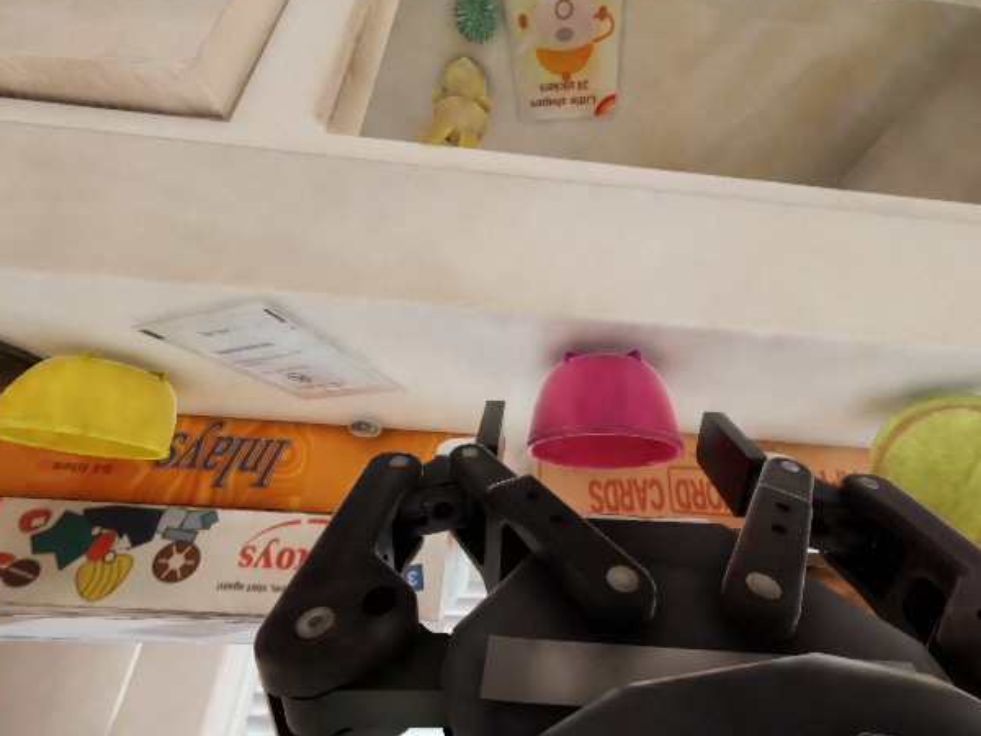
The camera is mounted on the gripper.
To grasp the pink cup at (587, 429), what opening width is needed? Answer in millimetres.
approximately 50 millimetres

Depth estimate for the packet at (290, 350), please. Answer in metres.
approximately 0.159 metres

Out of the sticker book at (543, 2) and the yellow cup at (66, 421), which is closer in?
the yellow cup

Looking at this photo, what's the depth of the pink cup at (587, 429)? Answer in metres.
approximately 0.135 metres

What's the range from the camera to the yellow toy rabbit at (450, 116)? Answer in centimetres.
approximately 39.7 centimetres

